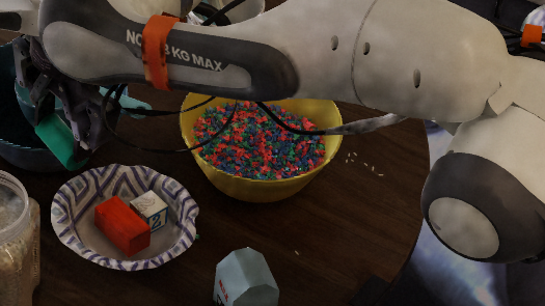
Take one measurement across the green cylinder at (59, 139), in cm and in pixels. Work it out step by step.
Real size ≈ 6.4 cm
Opposite edges: (42, 119), (82, 165)
Size in the image = √((82 - 42)² + (165 - 119)²) = 61 px
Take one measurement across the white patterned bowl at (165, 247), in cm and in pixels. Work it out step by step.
Real size ≈ 14.9 cm
Opposite edges: (51, 213), (194, 221)
Size in the image = √((194 - 51)² + (221 - 213)²) = 143 px
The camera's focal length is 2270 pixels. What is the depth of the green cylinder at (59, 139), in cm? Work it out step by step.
Distance from the camera = focal length · real size / size in the image = 2270 · 6.4 / 61 = 238.2 cm
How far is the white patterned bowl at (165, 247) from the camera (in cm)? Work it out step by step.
Distance from the camera = focal length · real size / size in the image = 2270 · 14.9 / 143 = 236.5 cm
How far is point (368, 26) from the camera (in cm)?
193.3
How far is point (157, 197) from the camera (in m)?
2.402
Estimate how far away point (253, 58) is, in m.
1.955
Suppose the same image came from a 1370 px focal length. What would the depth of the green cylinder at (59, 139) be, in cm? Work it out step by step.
Distance from the camera = focal length · real size / size in the image = 1370 · 6.4 / 61 = 143.7 cm
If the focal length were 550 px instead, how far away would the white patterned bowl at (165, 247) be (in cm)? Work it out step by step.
Distance from the camera = focal length · real size / size in the image = 550 · 14.9 / 143 = 57.3 cm
